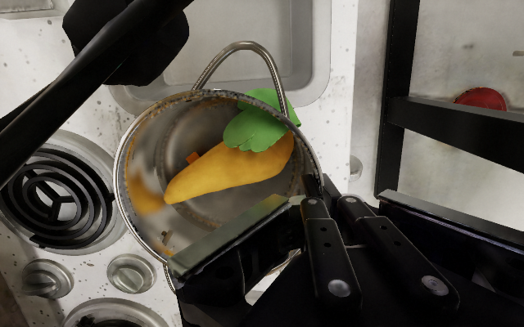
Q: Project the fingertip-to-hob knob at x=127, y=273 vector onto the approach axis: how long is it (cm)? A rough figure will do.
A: Along the gripper's pointing direction, the hob knob at x=127, y=273 lies ahead of the fingertips by 6 centimeters.
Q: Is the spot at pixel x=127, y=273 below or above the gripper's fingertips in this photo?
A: In the photo, the spot at pixel x=127, y=273 is below the gripper's fingertips.
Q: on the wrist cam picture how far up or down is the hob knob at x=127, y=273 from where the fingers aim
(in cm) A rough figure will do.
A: Aligning the fingers with the hob knob at x=127, y=273, as seen in the wrist camera, takes a vertical move of 13 centimeters down.
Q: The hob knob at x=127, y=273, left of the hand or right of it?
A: The hob knob at x=127, y=273 is positioned to the gripper's left.
